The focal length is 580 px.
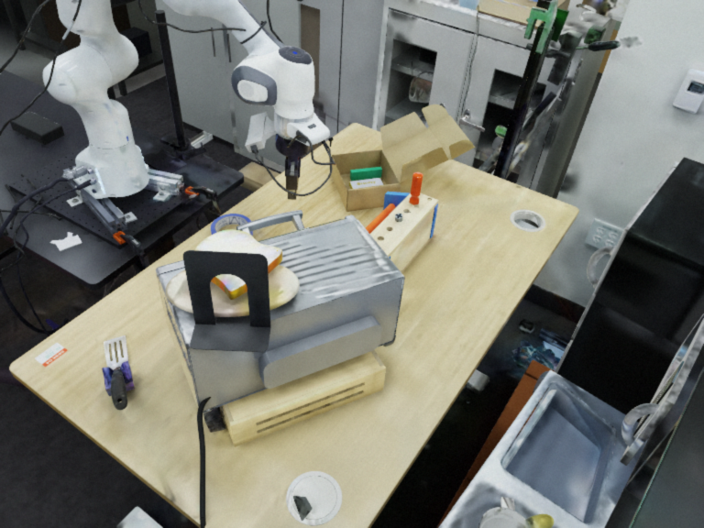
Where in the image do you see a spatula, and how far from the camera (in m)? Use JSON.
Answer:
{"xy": [115, 373], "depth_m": 1.088}

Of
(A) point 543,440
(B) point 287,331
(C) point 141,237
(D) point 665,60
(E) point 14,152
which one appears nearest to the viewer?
(B) point 287,331

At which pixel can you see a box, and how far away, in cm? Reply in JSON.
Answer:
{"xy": [410, 142], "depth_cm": 163.1}

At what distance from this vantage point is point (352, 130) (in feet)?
6.106

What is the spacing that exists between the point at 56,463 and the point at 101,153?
3.395 feet

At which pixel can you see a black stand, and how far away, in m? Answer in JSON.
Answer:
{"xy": [255, 269], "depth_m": 0.836}

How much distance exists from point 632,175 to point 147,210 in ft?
5.102

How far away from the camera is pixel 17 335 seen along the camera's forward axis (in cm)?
222.5

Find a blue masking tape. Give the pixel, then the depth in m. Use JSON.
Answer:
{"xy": [240, 219], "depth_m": 1.479}

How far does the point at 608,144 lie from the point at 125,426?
5.549ft

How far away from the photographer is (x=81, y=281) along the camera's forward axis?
1462 mm

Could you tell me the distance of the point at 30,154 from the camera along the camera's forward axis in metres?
1.831

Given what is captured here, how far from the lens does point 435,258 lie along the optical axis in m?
1.433

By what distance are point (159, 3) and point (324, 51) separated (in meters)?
0.993

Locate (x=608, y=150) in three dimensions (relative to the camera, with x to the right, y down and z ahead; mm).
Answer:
(858, -379, 1956)

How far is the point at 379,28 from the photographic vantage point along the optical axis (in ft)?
7.525

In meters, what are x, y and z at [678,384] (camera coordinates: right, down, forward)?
(0.405, 0.149, 0.723)

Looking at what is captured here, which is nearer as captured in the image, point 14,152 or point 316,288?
point 316,288

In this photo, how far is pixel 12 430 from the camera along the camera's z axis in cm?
194.3

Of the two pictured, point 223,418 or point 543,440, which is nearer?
point 223,418

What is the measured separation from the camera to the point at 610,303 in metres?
1.012
